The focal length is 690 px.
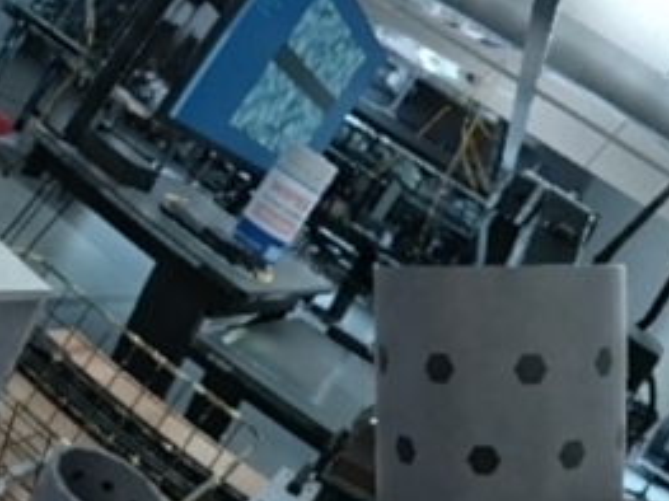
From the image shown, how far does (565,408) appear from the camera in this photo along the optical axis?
0.419 ft

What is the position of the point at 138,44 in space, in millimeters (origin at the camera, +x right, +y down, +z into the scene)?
(-325, -320, 1063)

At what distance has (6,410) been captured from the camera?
581mm

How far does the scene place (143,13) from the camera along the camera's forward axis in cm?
105.0

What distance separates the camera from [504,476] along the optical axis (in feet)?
0.42

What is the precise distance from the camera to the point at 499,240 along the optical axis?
56.2 cm

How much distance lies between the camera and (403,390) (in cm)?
14.0

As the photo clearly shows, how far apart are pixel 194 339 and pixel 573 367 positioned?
0.89 metres

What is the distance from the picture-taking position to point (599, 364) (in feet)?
0.43

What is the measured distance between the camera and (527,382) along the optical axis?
127mm

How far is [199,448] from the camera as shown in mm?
765

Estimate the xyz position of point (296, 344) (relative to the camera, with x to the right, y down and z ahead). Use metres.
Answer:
(-0.073, 0.173, 1.283)

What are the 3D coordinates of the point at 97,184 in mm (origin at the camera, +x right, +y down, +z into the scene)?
(-356, -91, 999)
